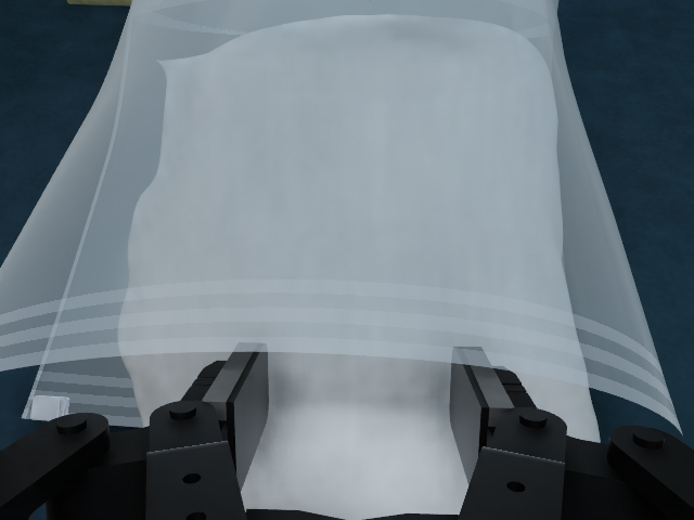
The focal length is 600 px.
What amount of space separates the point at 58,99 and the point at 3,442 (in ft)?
0.70

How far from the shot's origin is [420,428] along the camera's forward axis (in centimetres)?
16.1

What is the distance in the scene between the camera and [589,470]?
0.10m

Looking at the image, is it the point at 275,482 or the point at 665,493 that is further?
the point at 275,482

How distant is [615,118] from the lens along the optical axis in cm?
33.5

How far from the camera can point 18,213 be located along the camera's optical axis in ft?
0.97

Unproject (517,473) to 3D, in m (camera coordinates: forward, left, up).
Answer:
(0.085, -0.024, -0.030)

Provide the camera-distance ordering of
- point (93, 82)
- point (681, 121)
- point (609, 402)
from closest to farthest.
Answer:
point (609, 402)
point (681, 121)
point (93, 82)

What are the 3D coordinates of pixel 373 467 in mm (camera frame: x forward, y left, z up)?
(159, -7, -55)

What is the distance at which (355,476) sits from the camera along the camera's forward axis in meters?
0.16

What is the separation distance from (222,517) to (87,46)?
1.274 feet

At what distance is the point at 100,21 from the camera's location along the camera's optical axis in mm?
408

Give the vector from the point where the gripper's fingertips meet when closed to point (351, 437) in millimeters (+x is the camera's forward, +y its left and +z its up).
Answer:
(7, 2, -15)

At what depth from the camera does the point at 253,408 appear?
0.14 metres

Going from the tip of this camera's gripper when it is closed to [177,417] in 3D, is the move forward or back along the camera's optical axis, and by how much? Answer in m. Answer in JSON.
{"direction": "back", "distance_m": 0.043}

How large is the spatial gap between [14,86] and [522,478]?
0.38 meters

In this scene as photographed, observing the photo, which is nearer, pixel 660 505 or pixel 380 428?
pixel 660 505

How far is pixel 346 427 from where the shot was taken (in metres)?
0.16

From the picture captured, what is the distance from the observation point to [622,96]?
1.139 feet

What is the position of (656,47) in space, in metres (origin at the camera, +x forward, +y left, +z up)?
(0.379, -0.194, 0.134)

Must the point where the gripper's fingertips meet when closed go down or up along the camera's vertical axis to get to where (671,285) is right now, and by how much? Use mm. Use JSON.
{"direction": "up", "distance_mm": 21}

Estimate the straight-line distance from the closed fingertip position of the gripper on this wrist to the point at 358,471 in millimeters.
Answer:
24

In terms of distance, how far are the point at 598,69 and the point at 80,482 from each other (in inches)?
14.22

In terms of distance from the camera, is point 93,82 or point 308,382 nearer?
point 308,382

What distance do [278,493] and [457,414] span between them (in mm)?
54

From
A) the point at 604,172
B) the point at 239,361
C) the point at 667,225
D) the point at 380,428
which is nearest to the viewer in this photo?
the point at 239,361

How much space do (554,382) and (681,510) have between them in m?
0.09
